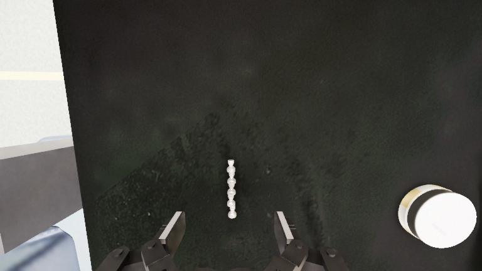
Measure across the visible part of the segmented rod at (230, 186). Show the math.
Actual span ≈ 8.0 cm
Edges: (230, 159), (232, 218)
Span in the image = √((232 - 230)² + (218 - 159)²) = 59 px
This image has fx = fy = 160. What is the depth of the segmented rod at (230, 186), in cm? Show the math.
Distance from the camera = focal length · actual span / span in the image = 160 · 8.0 / 59 = 21.7 cm
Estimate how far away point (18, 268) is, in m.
0.305
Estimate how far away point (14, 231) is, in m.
0.255
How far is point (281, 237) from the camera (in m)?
0.130
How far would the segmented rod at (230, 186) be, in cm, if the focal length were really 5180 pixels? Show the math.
Distance from the camera = focal length · actual span / span in the image = 5180 · 8.0 / 59 = 702.4 cm
